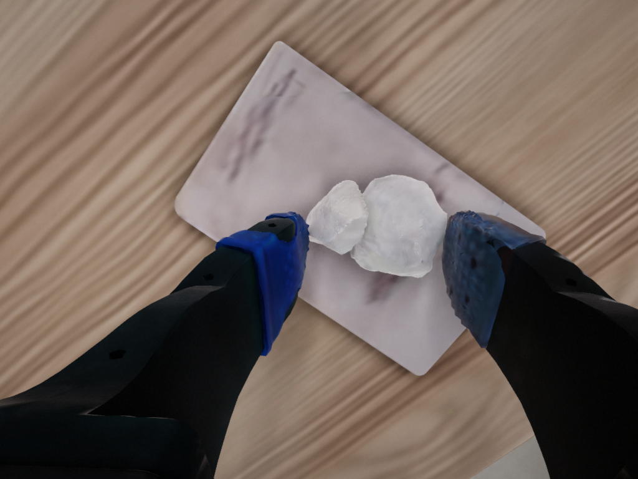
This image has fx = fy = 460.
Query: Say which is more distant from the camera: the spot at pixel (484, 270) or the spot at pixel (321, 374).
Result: the spot at pixel (321, 374)
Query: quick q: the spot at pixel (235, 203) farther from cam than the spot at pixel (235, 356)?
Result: yes
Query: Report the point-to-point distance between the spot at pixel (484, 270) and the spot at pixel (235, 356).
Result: 2 in
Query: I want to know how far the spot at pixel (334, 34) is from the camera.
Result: 5 in
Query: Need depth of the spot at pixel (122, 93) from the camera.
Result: 6 in
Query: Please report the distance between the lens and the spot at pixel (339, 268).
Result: 6 in
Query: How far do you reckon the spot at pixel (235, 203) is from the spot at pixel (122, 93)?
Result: 2 in
